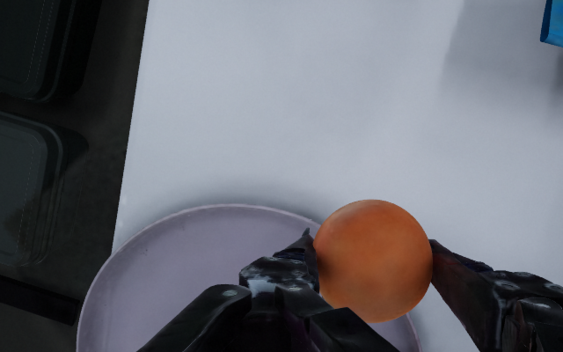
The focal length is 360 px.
* **the point at x=251, y=295/the point at x=182, y=138 closer to camera:** The point at x=251, y=295
* **camera range to the point at x=196, y=212:** 271 mm
* **sensor-to-point at x=432, y=232 distance:** 262 mm
* **distance camera to the point at x=142, y=338:** 297 mm
